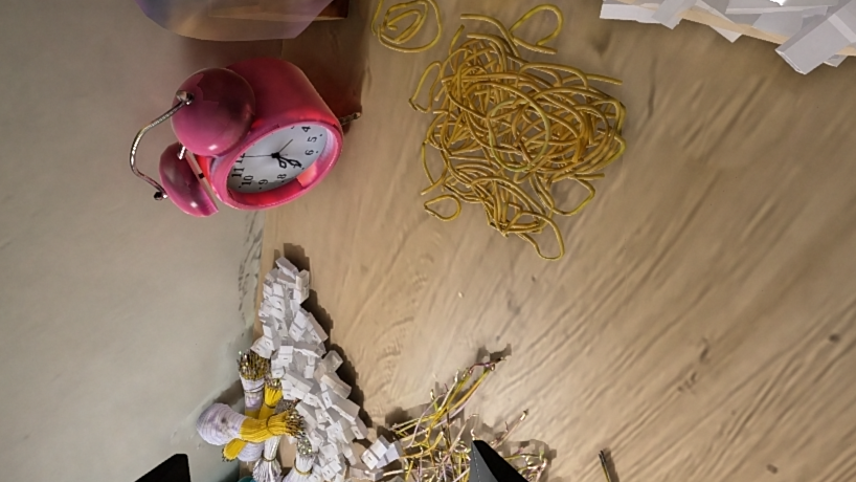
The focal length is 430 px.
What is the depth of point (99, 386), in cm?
35.6
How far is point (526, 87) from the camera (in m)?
0.219
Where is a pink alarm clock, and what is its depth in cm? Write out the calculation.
Pixel: (282, 153)
Endpoints: (189, 213), (297, 66)
Apparent size = √((297 − 189)² + (213 − 66)²) = 182 px
Real size ≈ 11.1 cm
Depth = focal length × real size / apparent size = 430 × 11.1 / 182 = 26.2 cm
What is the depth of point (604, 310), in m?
0.228
